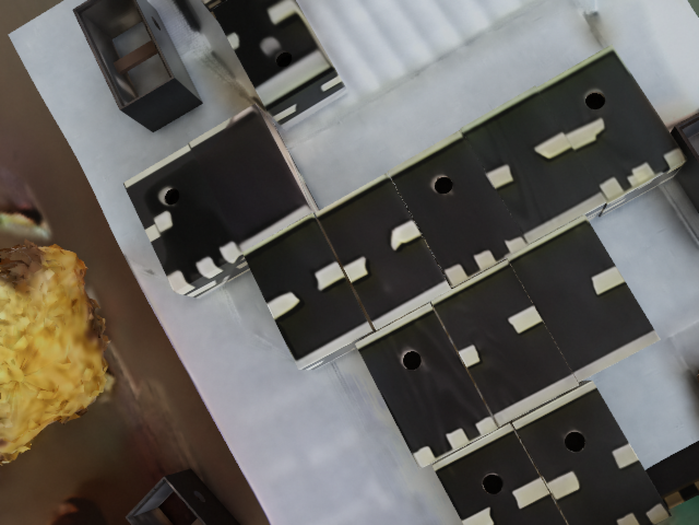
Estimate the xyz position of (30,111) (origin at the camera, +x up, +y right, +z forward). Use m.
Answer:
(0.348, -0.736, 1.854)

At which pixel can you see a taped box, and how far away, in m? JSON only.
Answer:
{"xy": [287, 42], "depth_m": 1.355}

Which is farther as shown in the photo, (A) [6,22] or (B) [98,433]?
(A) [6,22]

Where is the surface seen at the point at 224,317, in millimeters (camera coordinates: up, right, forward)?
(-98, -222, 1428)

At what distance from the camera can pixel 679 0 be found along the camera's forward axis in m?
1.349

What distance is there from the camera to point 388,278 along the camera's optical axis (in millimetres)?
1267

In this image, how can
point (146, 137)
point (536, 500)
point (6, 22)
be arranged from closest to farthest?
point (536, 500) < point (146, 137) < point (6, 22)

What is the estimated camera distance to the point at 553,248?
1.224 m

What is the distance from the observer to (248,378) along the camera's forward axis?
140.4cm

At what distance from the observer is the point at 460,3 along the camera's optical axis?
1423 millimetres

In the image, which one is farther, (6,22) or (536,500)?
(6,22)

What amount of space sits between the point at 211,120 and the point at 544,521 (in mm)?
891

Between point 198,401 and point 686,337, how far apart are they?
958 mm

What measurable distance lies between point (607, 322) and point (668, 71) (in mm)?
454

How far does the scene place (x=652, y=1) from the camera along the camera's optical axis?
1358mm

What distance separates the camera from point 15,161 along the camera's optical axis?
72.57 inches

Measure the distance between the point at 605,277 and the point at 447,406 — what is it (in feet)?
1.005

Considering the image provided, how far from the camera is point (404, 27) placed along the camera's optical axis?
56.56 inches
